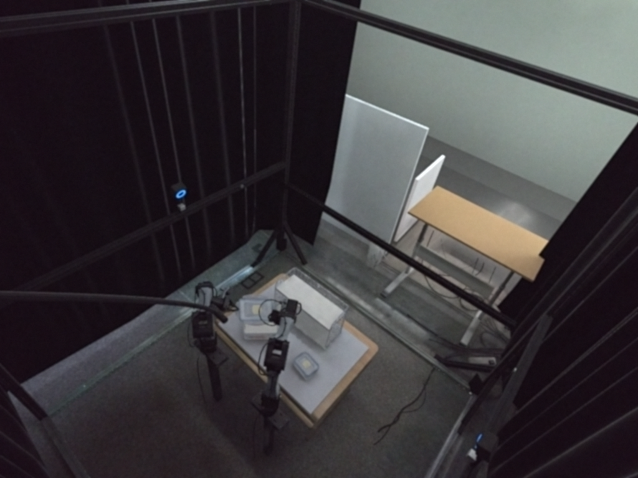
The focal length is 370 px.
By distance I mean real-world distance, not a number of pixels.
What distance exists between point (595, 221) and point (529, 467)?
142.3cm

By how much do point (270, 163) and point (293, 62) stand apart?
93.3cm

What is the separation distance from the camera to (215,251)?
305.4 cm

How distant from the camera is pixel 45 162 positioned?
170.7 cm

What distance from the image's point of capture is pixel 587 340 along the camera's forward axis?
197.2cm

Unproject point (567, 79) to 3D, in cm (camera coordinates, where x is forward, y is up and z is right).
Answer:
(140.9, 60.4, 94.5)

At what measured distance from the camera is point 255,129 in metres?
2.78

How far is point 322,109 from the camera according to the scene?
283.6 centimetres

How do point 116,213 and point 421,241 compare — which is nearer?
point 116,213

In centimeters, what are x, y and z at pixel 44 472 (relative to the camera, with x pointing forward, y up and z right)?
(185.4, -116.5, -137.1)

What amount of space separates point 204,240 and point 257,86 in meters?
1.19

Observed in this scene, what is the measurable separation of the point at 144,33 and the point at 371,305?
93.42 inches

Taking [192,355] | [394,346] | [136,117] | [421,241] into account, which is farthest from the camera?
[421,241]

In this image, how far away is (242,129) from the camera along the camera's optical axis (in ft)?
8.34

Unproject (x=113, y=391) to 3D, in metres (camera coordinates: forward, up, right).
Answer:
(2.347, -0.963, -1.302)

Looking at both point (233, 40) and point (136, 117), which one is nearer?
point (136, 117)

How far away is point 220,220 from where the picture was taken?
113.14 inches

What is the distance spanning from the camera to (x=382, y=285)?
324.9 centimetres

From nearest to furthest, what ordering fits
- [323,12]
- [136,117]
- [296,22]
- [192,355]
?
[136,117] < [296,22] < [323,12] < [192,355]

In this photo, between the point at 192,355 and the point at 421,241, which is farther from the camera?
the point at 421,241

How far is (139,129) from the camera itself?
6.482 feet

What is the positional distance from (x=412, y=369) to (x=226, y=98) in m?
2.26

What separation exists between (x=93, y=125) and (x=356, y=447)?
2302mm
